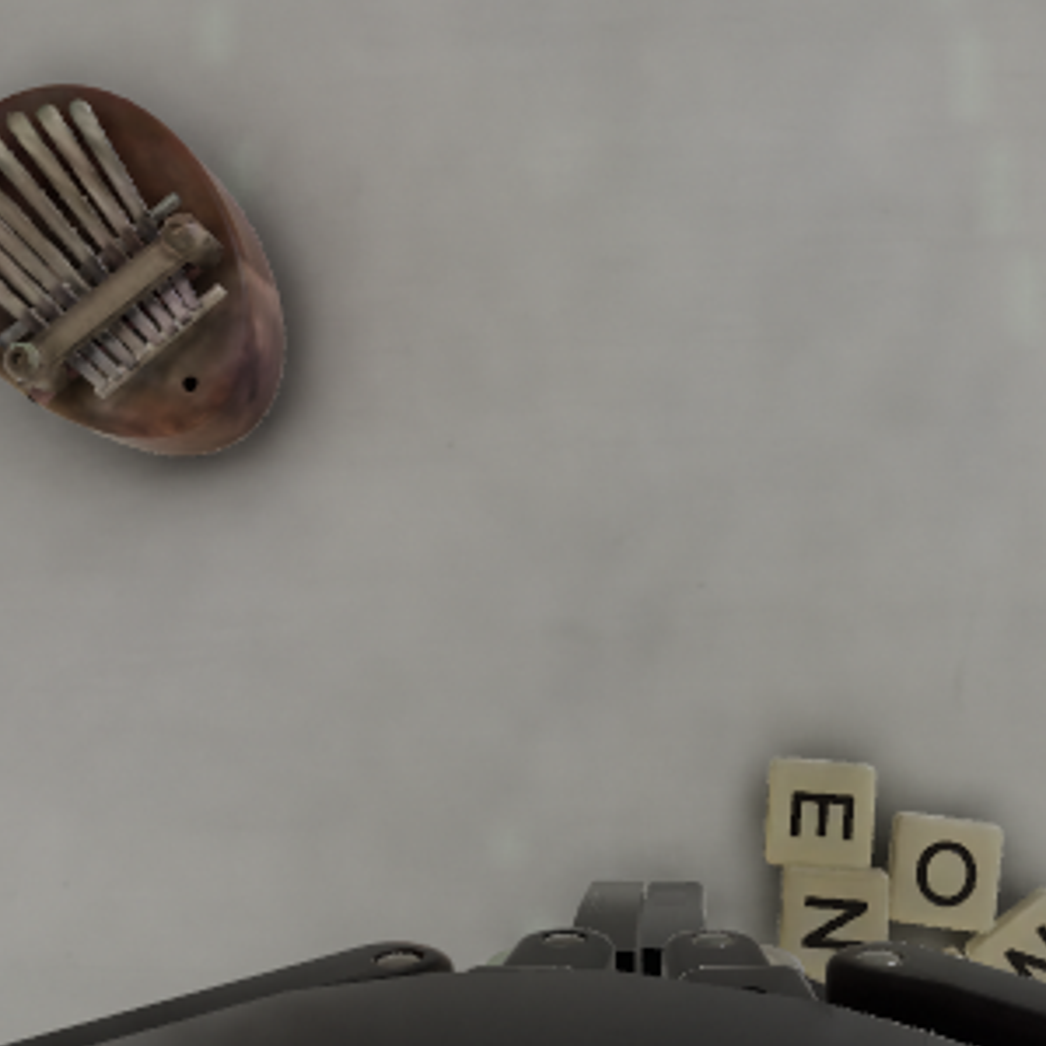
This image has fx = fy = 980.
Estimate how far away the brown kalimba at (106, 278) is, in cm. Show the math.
Real span ≈ 5.1 cm
Edge pixels: (5, 380), (212, 173)
Span in the image = √((212 − 5)² + (380 − 173)²) = 293 px
Distance from the camera = focal length × real span / span in the image = 980 × 5.1 / 293 = 17.1 cm
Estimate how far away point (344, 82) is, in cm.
19.5
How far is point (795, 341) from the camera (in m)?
0.189
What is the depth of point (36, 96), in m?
0.176
